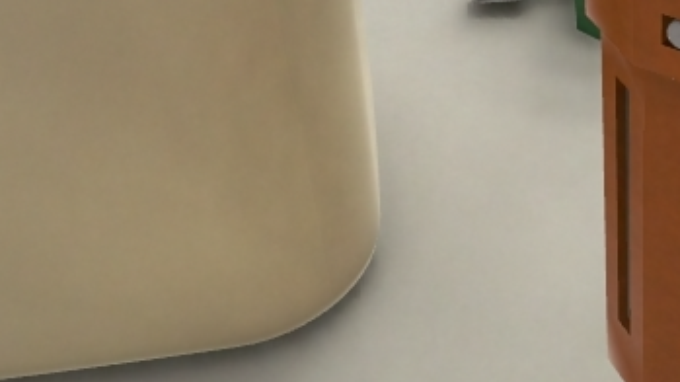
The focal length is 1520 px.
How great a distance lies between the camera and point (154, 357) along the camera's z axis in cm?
49.8

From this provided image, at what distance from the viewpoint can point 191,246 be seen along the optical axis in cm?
46.1

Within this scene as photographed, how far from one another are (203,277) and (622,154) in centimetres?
17.9

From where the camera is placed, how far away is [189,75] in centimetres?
41.7

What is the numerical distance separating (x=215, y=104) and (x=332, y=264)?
86 mm

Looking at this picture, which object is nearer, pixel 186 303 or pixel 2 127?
pixel 2 127

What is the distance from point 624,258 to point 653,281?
0.01 metres

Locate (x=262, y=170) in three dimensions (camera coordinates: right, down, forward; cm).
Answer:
(-2.3, -0.6, 44.7)

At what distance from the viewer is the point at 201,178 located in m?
0.44

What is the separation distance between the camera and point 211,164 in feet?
1.44

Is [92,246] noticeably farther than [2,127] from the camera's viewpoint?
Yes

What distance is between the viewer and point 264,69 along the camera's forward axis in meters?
0.43

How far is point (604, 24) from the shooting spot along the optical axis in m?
0.30

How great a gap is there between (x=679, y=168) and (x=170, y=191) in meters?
0.18

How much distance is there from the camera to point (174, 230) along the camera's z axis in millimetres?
456

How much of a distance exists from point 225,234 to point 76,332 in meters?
0.06

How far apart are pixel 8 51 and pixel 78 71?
0.02 metres

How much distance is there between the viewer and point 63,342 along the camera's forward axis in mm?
488

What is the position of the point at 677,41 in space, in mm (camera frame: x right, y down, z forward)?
(63, -28, 284)

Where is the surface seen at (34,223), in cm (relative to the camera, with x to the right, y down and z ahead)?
(-9.0, 1.0, 45.0)
